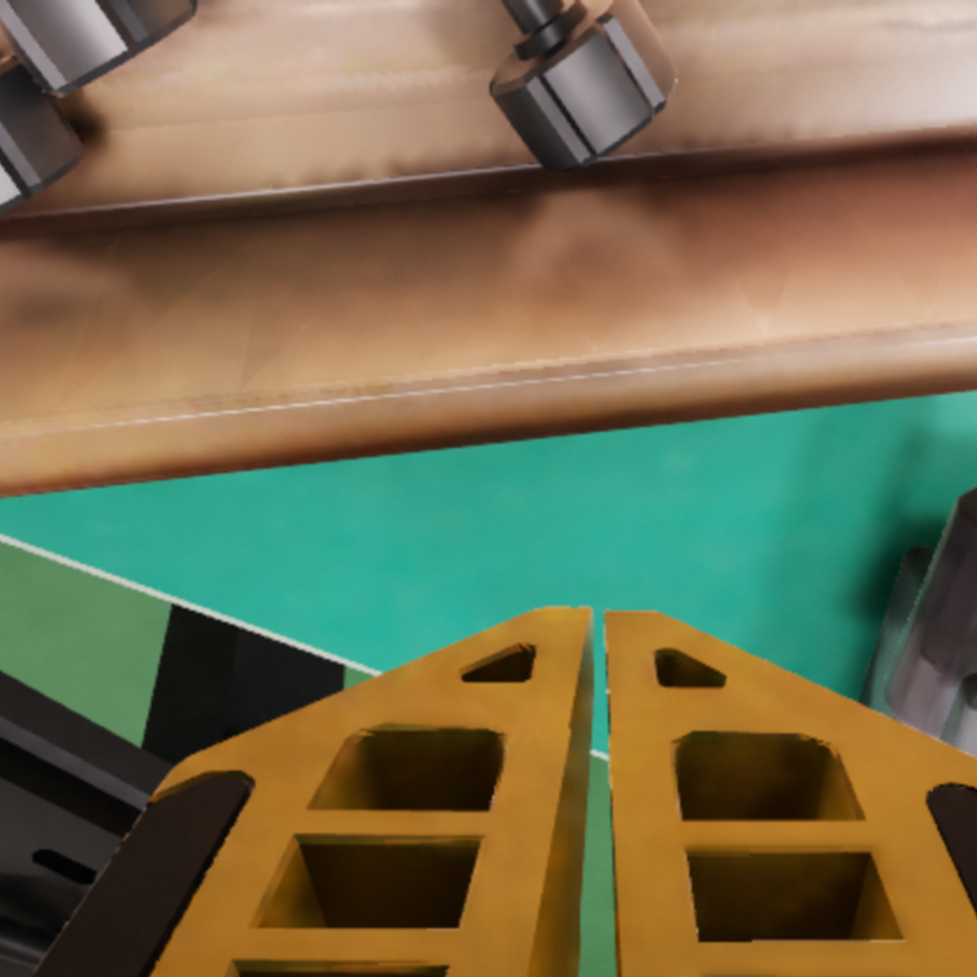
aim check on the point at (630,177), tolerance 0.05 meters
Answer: Yes.
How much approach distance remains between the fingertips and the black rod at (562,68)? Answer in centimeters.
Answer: Estimated 10.5 centimeters.
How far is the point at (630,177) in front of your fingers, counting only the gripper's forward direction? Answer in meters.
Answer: The point at (630,177) is 0.127 meters ahead.
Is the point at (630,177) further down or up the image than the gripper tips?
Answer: The point at (630,177) is further up in the image.
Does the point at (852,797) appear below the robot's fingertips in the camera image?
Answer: Yes.
